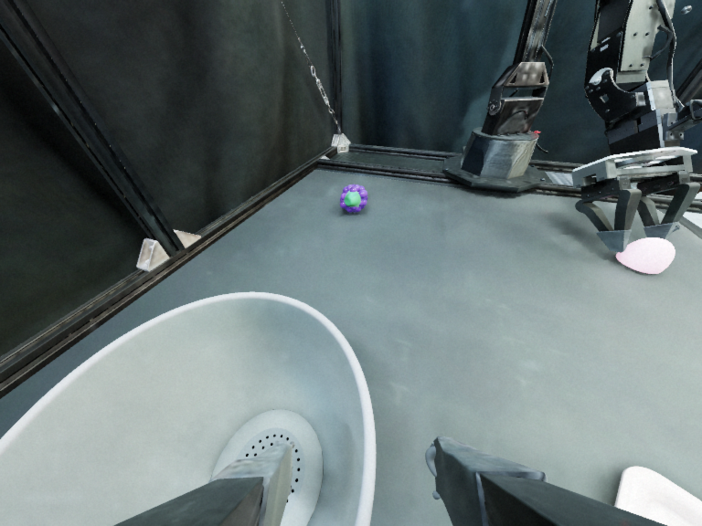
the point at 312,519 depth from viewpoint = 126 millimeters
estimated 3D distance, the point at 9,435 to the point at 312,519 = 138 millimeters
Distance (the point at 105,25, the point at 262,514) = 414 millimeters
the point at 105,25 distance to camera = 224 millimeters
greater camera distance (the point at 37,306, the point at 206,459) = The point at 37,306
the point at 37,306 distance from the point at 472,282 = 458 millimeters
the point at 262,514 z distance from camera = 47 millimeters
